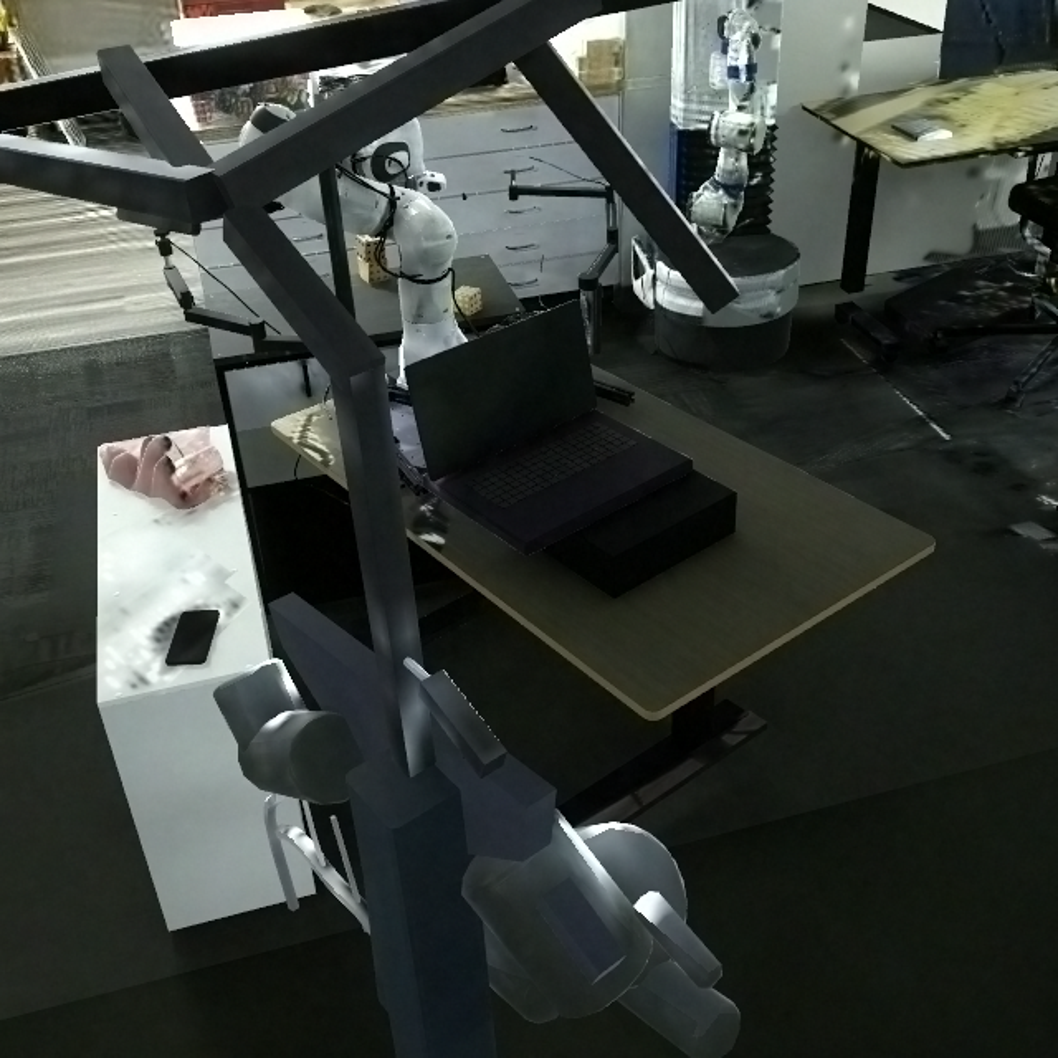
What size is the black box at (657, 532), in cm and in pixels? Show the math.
Real size ~ 32.2 cm
Opposite edges: (577, 574), (737, 491)
Size in the image = sqrt((737 - 577)**2 + (574 - 491)**2) = 180 px
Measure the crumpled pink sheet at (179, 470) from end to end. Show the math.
Real size ~ 23.9 cm
Opposite edges: (116, 482), (223, 463)
Size in the image = sqrt((223 - 116)**2 + (482 - 463)**2) = 109 px
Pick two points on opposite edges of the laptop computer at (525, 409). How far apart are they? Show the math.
Real size ~ 39.6 cm
Opposite edges: (486, 333), (585, 525)
Size in the image = sqrt((585 - 486)**2 + (525 - 333)**2) = 216 px
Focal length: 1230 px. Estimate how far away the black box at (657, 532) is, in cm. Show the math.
Depth = focal length * real size / size in the image = 1230 * 32.2 / 180 = 220.0 cm
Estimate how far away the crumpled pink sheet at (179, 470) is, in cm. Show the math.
Depth = focal length * real size / size in the image = 1230 * 23.9 / 109 = 269.7 cm
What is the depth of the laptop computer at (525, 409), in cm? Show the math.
Depth = focal length * real size / size in the image = 1230 * 39.6 / 216 = 225.5 cm
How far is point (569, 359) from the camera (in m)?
2.313
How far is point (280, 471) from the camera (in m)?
3.066
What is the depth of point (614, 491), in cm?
213.6
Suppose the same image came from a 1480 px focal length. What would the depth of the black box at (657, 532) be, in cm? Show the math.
Depth = focal length * real size / size in the image = 1480 * 32.2 / 180 = 264.8 cm
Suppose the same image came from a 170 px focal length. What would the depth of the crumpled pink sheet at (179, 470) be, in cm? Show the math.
Depth = focal length * real size / size in the image = 170 * 23.9 / 109 = 37.3 cm
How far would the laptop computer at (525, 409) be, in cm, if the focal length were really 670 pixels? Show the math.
Depth = focal length * real size / size in the image = 670 * 39.6 / 216 = 122.8 cm
